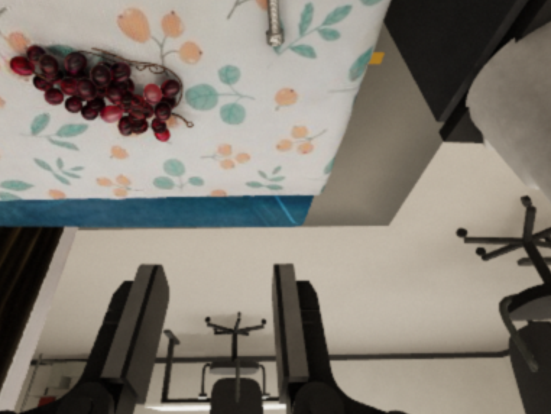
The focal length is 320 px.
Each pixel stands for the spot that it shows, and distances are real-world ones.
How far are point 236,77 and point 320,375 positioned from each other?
0.942ft

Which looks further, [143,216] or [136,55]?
[143,216]

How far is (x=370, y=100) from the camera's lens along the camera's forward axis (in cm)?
117.4

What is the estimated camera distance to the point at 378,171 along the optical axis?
151.8cm

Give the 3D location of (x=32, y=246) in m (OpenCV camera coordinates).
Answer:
(-0.616, 0.099, 0.775)

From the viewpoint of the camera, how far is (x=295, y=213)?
53.5 cm

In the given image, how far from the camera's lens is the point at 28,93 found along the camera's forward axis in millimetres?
308

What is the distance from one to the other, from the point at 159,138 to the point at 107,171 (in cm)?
13.2

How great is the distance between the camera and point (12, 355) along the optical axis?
67.9cm

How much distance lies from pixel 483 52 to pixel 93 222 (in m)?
0.575

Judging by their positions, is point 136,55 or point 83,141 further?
point 83,141

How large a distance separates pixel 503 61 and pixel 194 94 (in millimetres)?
291

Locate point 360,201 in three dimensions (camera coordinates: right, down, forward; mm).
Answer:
(439, -33, 1721)

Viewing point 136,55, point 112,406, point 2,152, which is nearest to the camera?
point 112,406

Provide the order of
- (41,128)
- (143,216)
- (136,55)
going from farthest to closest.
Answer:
(143,216)
(41,128)
(136,55)

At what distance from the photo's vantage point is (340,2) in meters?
0.259

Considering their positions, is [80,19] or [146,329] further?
[80,19]

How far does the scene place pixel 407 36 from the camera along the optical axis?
0.447 meters

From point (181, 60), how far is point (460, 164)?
1.529 metres

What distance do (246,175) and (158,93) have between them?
0.589ft

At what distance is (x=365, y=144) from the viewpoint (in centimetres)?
136.0

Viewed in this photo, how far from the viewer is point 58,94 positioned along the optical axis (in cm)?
28.5

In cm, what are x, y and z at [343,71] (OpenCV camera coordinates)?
(6.6, -13.5, 31.7)
